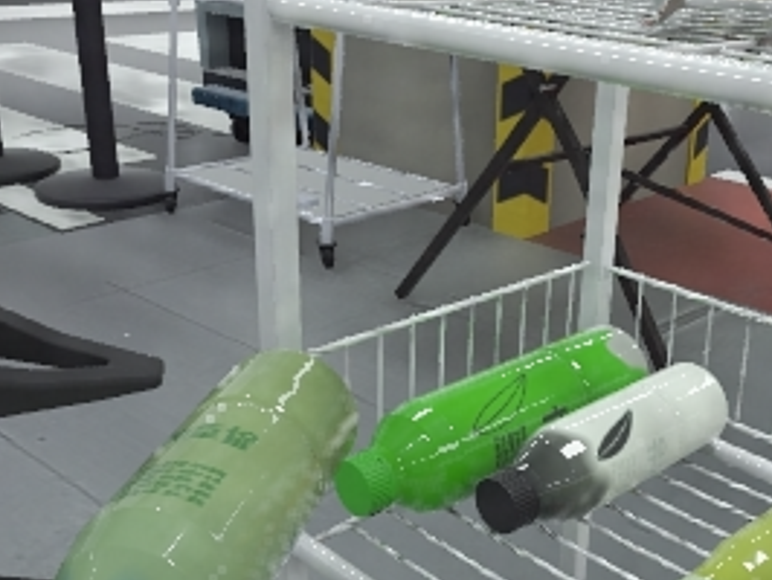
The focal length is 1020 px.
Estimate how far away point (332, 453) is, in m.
0.35
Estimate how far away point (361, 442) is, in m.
1.36
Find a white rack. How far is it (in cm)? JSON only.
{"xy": [700, 73], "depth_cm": 29.5}
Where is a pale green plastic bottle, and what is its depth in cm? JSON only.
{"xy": [193, 558], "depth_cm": 26.3}
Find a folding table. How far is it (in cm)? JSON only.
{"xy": [770, 204], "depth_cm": 189.2}
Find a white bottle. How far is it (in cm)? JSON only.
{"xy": [619, 459], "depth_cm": 54.4}
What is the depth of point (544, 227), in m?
2.27
